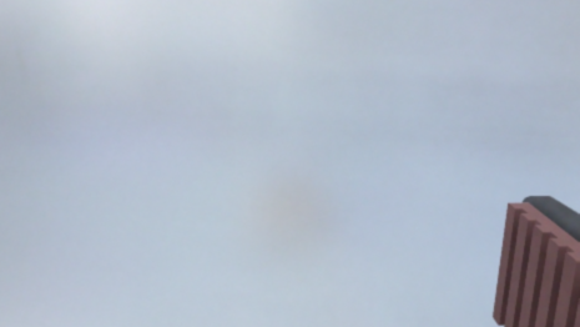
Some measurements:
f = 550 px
[request] how far ahead along the gripper direction is point (541, 54)
(A) 42 cm
(B) 29 cm
[reply] (B)
[request] Left or right: which way must the jaws travel to line up with point (541, 54)?
(A) right
(B) left
[reply] (A)
[request] What's the spacing between the jaw tips and point (568, 147)?
(A) 30 cm
(B) 45 cm
[reply] (A)
[request] Report the distance point (115, 24) lies ahead of the fingertips along the gripper's heading.
(A) 65 cm
(B) 30 cm
[reply] (B)
